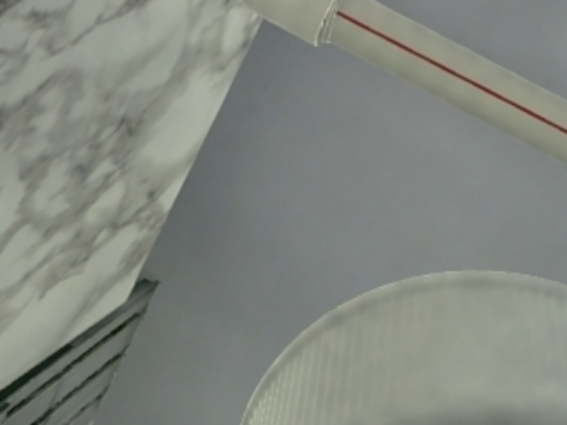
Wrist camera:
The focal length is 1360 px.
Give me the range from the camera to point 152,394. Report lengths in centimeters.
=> Roughly 85.2cm from the viewpoint.
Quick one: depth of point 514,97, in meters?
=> Looks like 0.574m.
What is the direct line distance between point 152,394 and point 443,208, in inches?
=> About 8.6in.
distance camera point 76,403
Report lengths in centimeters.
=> It's about 79.3cm away.
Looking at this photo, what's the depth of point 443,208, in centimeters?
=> The depth is 77.6cm.
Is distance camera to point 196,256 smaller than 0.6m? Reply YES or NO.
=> NO
